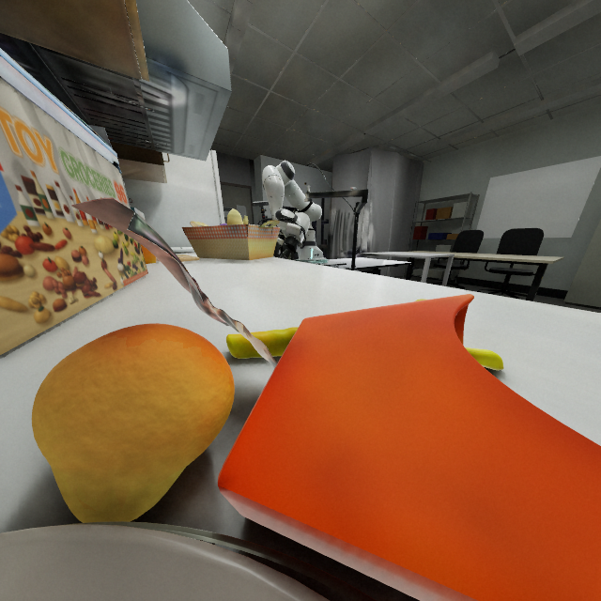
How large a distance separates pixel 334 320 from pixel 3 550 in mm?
75

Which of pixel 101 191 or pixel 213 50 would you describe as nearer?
pixel 101 191

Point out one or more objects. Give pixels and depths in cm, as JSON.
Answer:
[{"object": "basket", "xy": [257, 242], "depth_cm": 57.8}, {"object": "white door", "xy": [216, 177], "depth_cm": 175.3}]

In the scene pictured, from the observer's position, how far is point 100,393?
3.2 cm

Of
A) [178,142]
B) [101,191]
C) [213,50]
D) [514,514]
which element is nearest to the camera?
[514,514]

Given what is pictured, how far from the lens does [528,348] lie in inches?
4.15

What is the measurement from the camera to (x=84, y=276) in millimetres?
167

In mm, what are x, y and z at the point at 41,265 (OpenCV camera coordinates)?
(-176, -24, 127)

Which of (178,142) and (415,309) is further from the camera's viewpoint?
(178,142)

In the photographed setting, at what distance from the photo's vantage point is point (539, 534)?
0.060 feet

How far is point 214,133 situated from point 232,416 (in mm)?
1290

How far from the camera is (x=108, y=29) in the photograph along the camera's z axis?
1.336 ft

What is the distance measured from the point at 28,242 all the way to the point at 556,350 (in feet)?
1.060

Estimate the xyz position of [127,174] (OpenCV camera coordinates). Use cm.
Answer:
(-120.4, -87.8, 130.1)

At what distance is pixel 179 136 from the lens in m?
0.957

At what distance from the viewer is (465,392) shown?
3.3cm

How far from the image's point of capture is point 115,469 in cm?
3.1

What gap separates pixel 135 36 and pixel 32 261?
67.4cm
